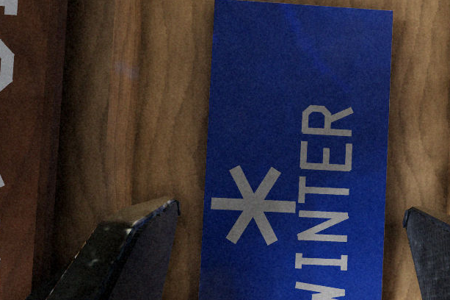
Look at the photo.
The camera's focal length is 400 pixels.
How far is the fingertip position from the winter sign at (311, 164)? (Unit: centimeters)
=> approximately 1.4cm
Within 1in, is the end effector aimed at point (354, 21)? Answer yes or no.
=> no
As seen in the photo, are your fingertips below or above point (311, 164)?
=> below
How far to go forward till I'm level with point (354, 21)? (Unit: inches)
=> approximately 1.1in
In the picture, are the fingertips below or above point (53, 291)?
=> above
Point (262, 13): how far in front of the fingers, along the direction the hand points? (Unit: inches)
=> approximately 1.1in
